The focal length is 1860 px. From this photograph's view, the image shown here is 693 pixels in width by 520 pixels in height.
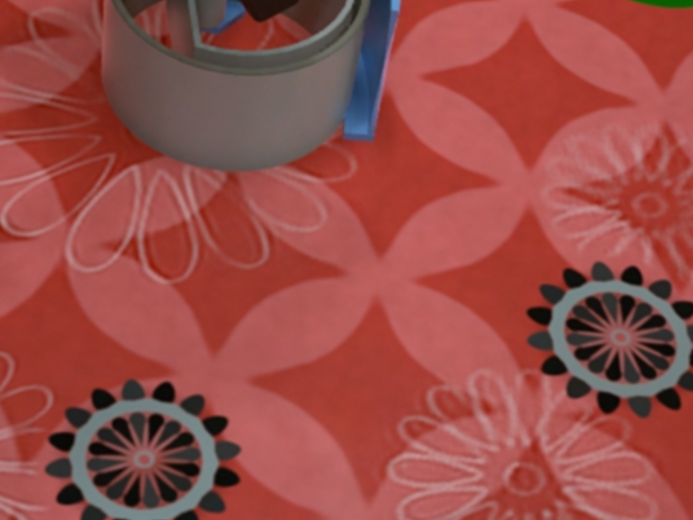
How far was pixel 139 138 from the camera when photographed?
59.0cm

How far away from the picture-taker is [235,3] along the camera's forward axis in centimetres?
63.2

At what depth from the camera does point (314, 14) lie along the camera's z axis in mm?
620

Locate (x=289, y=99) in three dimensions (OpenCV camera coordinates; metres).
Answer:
(-0.017, -0.049, 0.567)

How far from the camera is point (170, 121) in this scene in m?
0.575

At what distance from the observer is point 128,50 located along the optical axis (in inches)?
22.27

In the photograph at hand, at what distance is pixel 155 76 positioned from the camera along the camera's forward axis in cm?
56.3

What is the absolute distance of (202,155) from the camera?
0.583 meters

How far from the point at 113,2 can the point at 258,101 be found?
0.053m

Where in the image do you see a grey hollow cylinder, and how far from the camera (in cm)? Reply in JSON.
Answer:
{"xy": [201, 118], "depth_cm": 56.9}

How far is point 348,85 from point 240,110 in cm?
4.3

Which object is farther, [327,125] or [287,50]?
[327,125]

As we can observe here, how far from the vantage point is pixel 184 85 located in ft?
1.837

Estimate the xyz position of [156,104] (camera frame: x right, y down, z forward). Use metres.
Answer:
(-0.058, -0.048, 0.572)

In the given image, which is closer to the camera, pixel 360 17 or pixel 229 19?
pixel 360 17

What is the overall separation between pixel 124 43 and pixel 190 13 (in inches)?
0.90
